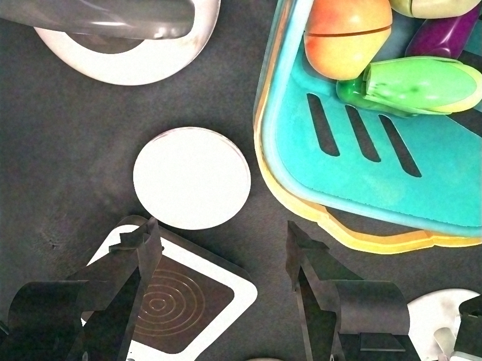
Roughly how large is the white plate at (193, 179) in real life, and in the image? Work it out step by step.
Physical size ≈ 9.8 cm
Opposite edges: (133, 179), (250, 179)
Size in the image = 250 − 133 = 117 px
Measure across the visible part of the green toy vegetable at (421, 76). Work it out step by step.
Physical size ≈ 3.7 cm
Opposite edges: (420, 113), (423, 56)
Size in the image = √((423 − 420)² + (113 − 56)²) = 57 px
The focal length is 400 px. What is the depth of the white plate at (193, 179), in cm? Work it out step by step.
Distance from the camera = focal length × physical size ÷ size in the image = 400 × 9.8 ÷ 117 = 33.5 cm
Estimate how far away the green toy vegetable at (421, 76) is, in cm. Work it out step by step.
Distance from the camera = focal length × physical size ÷ size in the image = 400 × 3.7 ÷ 57 = 26.0 cm
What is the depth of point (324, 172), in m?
0.228
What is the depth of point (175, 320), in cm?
38.6
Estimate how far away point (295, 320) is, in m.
0.450
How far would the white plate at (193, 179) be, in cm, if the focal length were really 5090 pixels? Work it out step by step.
Distance from the camera = focal length × physical size ÷ size in the image = 5090 × 9.8 ÷ 117 = 426.3 cm
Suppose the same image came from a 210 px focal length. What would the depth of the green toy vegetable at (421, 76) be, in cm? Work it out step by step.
Distance from the camera = focal length × physical size ÷ size in the image = 210 × 3.7 ÷ 57 = 13.6 cm
